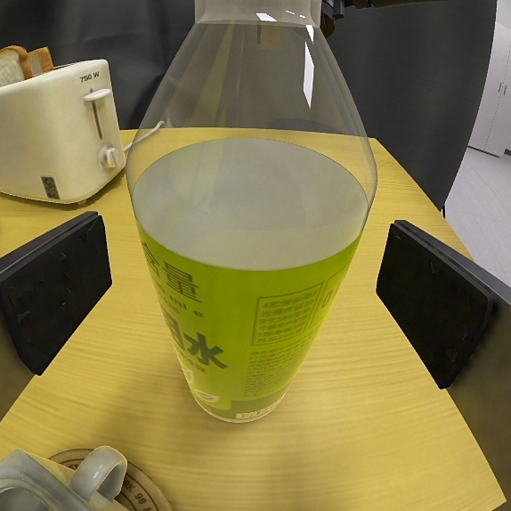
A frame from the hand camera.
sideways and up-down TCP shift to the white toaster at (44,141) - Left 22 cm; up 4 cm
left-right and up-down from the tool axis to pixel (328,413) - Right 6 cm; down 13 cm
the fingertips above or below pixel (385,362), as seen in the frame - Above
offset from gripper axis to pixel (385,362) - Right 11 cm; down 12 cm
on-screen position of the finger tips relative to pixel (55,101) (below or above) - Below
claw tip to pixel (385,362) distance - 17 cm
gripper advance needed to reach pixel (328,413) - 3 cm
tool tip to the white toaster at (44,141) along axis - 18 cm
